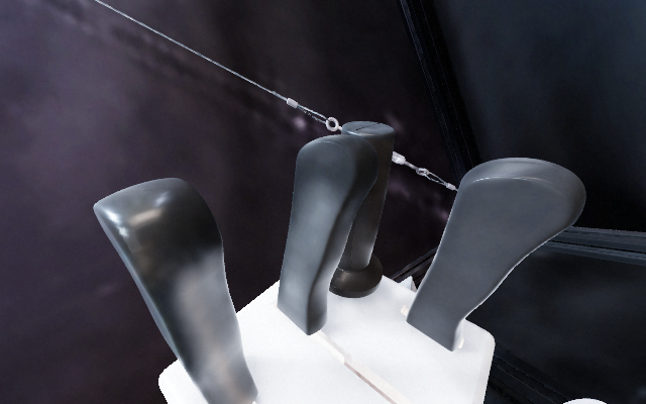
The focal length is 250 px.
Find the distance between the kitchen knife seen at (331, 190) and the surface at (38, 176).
0.259 meters
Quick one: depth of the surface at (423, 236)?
0.314 meters
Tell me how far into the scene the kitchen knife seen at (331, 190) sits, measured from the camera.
0.054 meters
